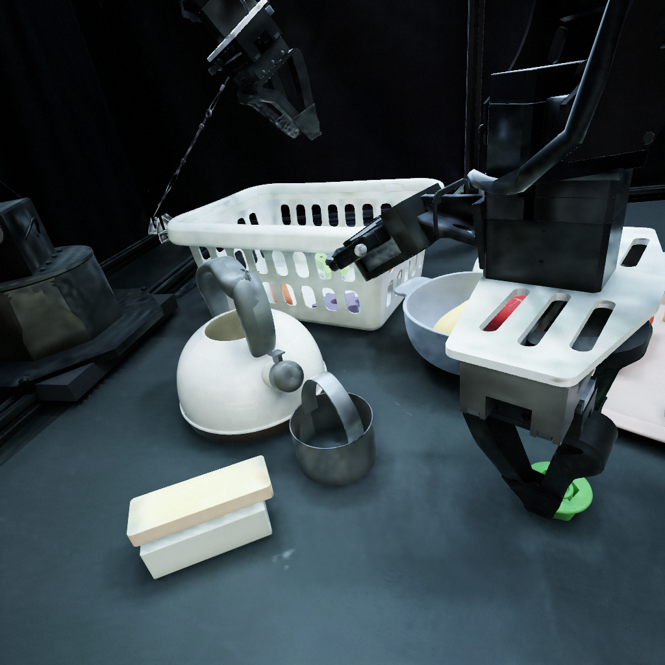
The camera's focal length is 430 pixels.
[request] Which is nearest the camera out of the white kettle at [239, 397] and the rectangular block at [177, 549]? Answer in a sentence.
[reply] In the depth comparison of the white kettle at [239, 397] and the rectangular block at [177, 549], the closer one is the rectangular block.
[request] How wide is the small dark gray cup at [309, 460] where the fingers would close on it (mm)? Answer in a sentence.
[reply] The estimated width of the small dark gray cup at [309, 460] is 57 millimeters.
